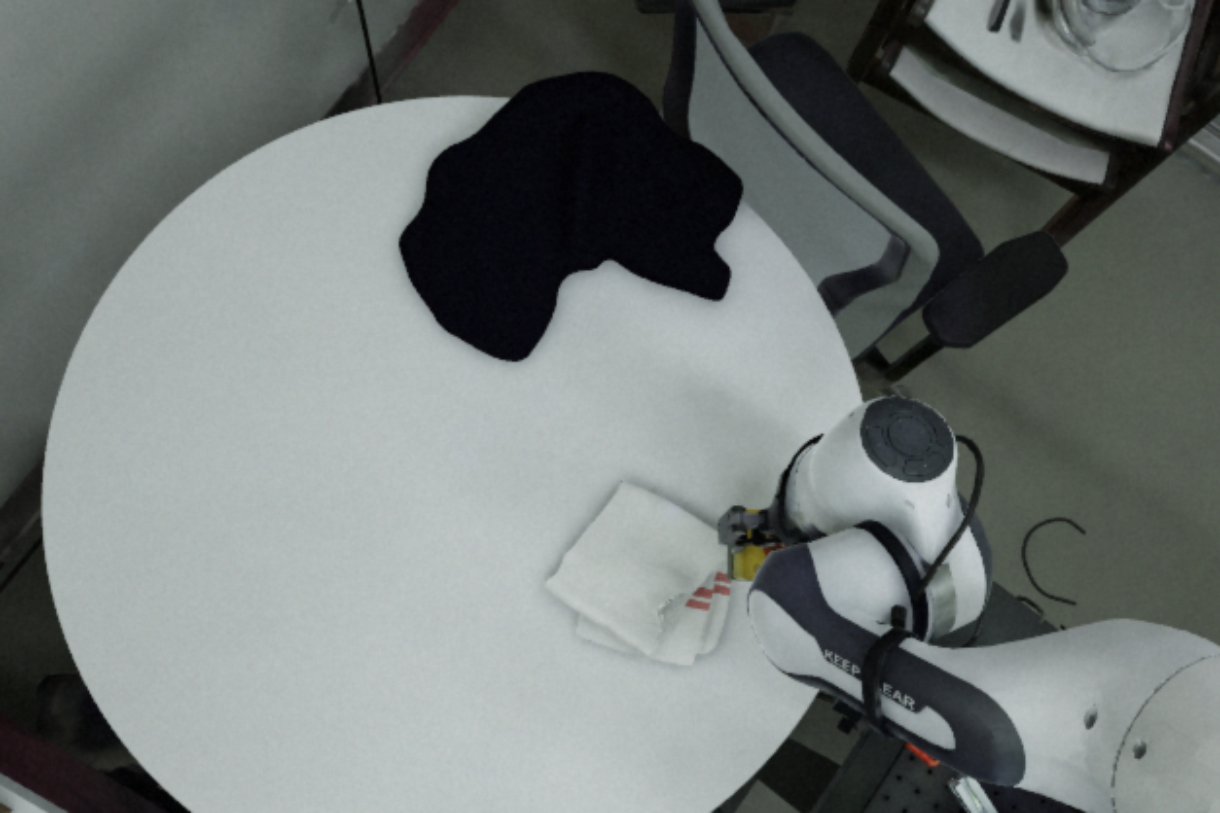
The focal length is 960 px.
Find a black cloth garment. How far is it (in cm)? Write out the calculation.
Position in the image: (645, 193)
Edge pixels: (403, 259), (723, 161)
Apparent size = √((723 - 403)² + (259 - 161)²) = 335 px
Real size ≈ 38.7 cm
Depth = focal length × real size / apparent size = 960 × 38.7 / 335 = 110.9 cm
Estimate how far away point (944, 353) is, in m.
2.028
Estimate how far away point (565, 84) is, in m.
1.088
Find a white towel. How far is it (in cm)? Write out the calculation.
Position in the image: (656, 607)
Edge pixels: (579, 538), (721, 630)
Apparent size = √((721 - 579)² + (630 - 538)²) = 169 px
Real size ≈ 19.2 cm
Depth = focal length × real size / apparent size = 960 × 19.2 / 169 = 109.1 cm
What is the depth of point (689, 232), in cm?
113.8
